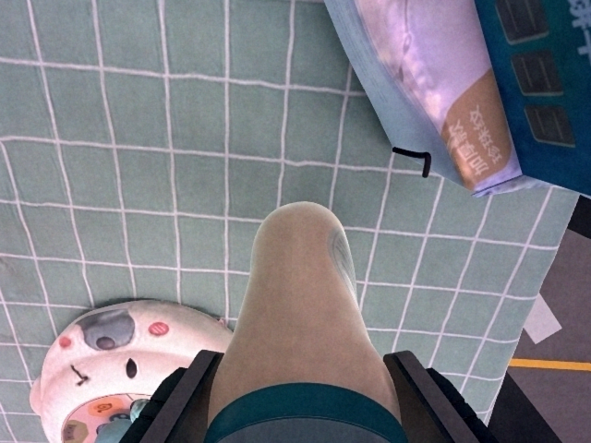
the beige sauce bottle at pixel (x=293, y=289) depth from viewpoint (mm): 86
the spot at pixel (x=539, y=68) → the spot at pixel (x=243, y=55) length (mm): 155
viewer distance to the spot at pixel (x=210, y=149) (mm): 206
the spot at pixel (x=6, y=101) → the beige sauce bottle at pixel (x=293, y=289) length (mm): 237
